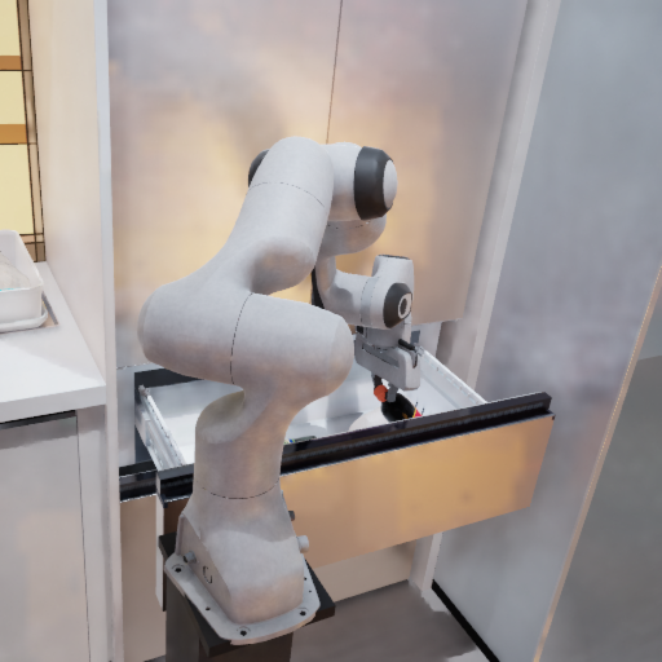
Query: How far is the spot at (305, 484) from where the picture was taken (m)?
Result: 1.35 m, roughly.
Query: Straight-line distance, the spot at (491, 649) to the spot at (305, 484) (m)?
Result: It comes to 0.94 m.
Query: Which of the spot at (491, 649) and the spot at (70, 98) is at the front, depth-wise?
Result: The spot at (70, 98) is closest.
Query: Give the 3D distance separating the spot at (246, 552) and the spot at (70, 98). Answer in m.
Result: About 0.85 m.
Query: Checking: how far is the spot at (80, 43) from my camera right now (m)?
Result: Somewhere near 1.22 m.
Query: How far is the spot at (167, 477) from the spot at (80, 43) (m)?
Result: Around 0.69 m, point to point.
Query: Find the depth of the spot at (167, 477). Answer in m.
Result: Estimated at 1.24 m.
